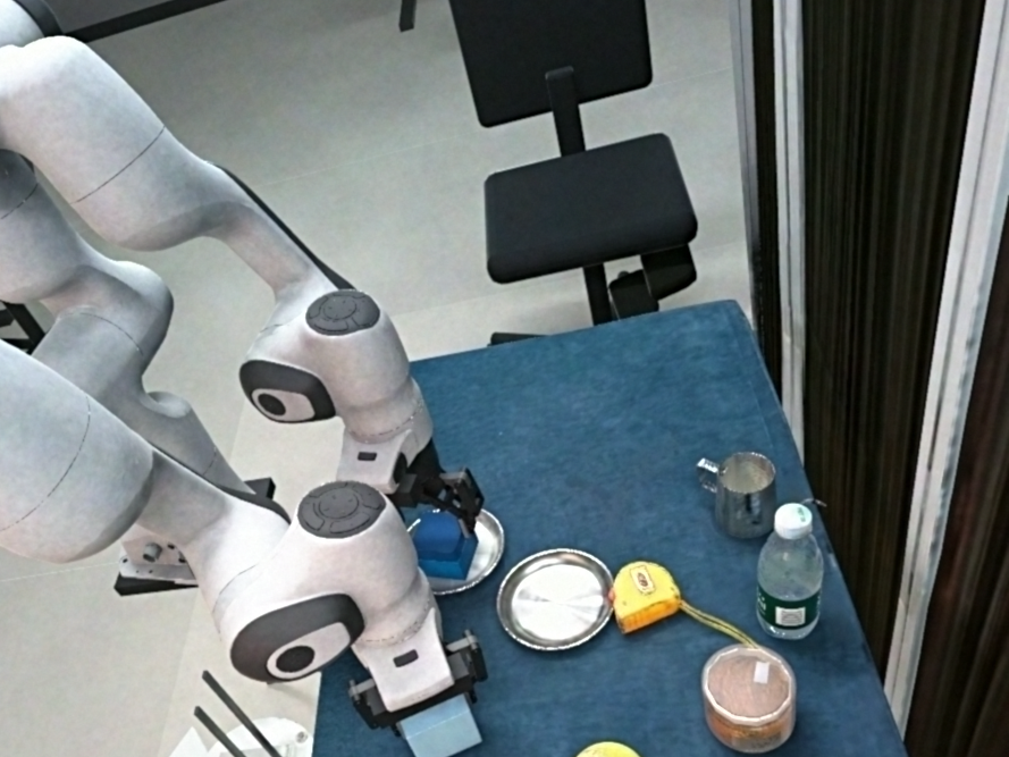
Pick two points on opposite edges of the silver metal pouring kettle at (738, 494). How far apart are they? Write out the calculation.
Real size ≈ 9.6 cm
Edges: (733, 455), (745, 537)
Size in pixels = √((745 − 733)² + (537 − 455)²) = 83 px
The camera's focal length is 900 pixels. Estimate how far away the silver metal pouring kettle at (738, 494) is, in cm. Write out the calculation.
Distance = focal length × real size / size in pixels = 900 × 9.6 / 83 = 104.1 cm
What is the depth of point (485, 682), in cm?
100.7
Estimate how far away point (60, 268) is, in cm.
92.8
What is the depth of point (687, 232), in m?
1.819
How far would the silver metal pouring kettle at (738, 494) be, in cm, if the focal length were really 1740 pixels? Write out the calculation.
Distance = focal length × real size / size in pixels = 1740 × 9.6 / 83 = 201.3 cm
